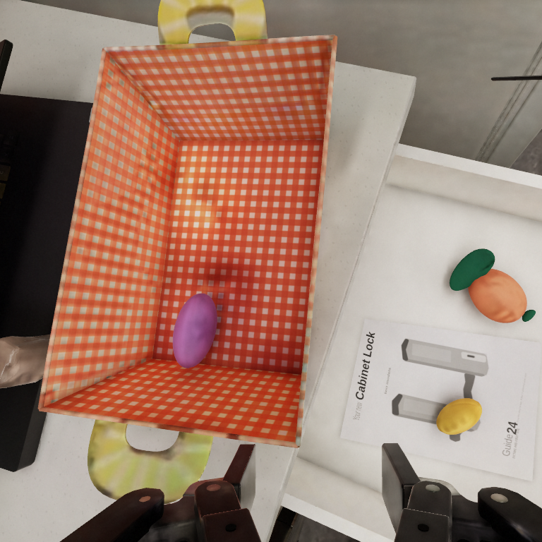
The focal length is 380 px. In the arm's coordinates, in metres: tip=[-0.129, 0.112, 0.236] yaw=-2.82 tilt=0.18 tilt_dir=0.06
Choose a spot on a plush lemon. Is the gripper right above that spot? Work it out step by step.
Plush lemon: pixel (464, 418)
Going straight down, the gripper lands at: (359, 370)
Error right in the image ≈ 0.112 m
Error up in the image ≈ -0.040 m
Image right, in the arm's axes = (cos(yaw), sin(yaw)) = (cos(-2.82), sin(-2.82)) = (-0.949, -0.316)
Image up, in the arm's axes = (-sin(yaw), cos(yaw)) = (0.316, -0.949)
Move = error right · image right + error up · image up = 0.112 · (-0.949, -0.316) + (-0.040) · (0.316, -0.949) = (-0.119, 0.003) m
Target = tip + move = (-0.129, 0.112) + (-0.119, 0.003) = (-0.248, 0.115) m
Length of the move = √((-0.119)² + 0.003²) = 0.119 m
Lined up (within 0.02 m)? 0.119 ≥ 0.02, so no
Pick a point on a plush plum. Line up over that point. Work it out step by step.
Plush plum: pixel (190, 320)
Going straight down, the gripper lands at: (359, 370)
Error right in the image ≈ -0.119 m
Error up in the image ≈ 0.062 m
Image right, in the arm's axes = (cos(yaw), sin(yaw)) = (cos(-2.82), sin(-2.82)) = (-0.949, -0.316)
Image up, in the arm's axes = (-sin(yaw), cos(yaw)) = (0.316, -0.949)
Move = error right · image right + error up · image up = -0.119 · (-0.949, -0.316) + 0.062 · (0.316, -0.949) = (0.133, -0.021) m
Target = tip + move = (-0.129, 0.112) + (0.133, -0.021) = (0.004, 0.091) m
Length of the move = √(0.133² + (-0.021)²) = 0.135 m
Lined up already (within 0.02 m)? 0.135 ≥ 0.02, so no
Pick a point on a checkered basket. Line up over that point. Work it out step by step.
Checkered basket: pixel (231, 161)
Going straight down, the gripper lands at: (359, 370)
Error right in the image ≈ -0.109 m
Error up in the image ≈ 0.211 m
Image right, in the arm's axes = (cos(yaw), sin(yaw)) = (cos(-2.82), sin(-2.82)) = (-0.949, -0.316)
Image up, in the arm's axes = (-sin(yaw), cos(yaw)) = (0.316, -0.949)
Move = error right · image right + error up · image up = -0.109 · (-0.949, -0.316) + 0.211 · (0.316, -0.949) = (0.170, -0.166) m
Target = tip + move = (-0.129, 0.112) + (0.170, -0.166) = (0.041, -0.054) m
Length of the move = √(0.170² + (-0.166)²) = 0.238 m
Lined up already (within 0.02 m)? 0.238 ≥ 0.02, so no
